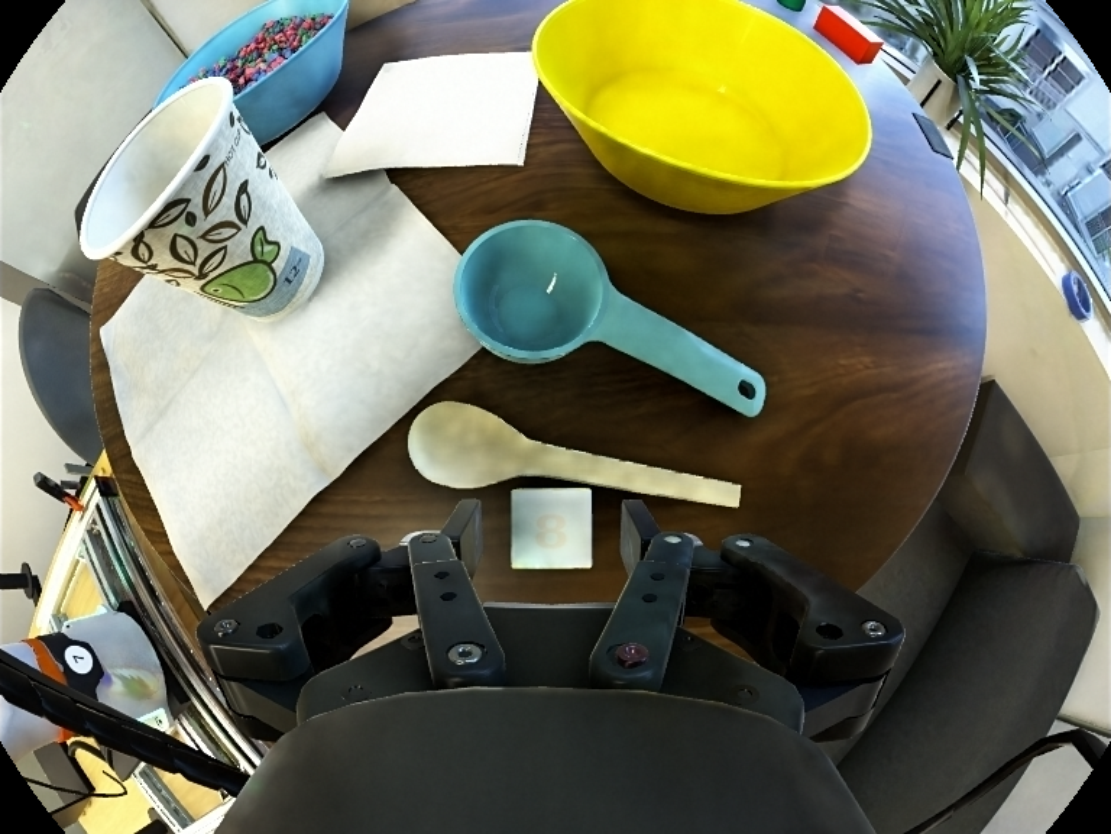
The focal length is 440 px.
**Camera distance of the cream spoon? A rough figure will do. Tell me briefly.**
The depth at the cream spoon is 7 in.

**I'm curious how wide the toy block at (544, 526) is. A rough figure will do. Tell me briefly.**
Width-wise, the toy block at (544, 526) comes in at 1 in.

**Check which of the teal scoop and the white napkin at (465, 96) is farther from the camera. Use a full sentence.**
In this photo, of the teal scoop and the white napkin at (465, 96), the more distant one is the white napkin.

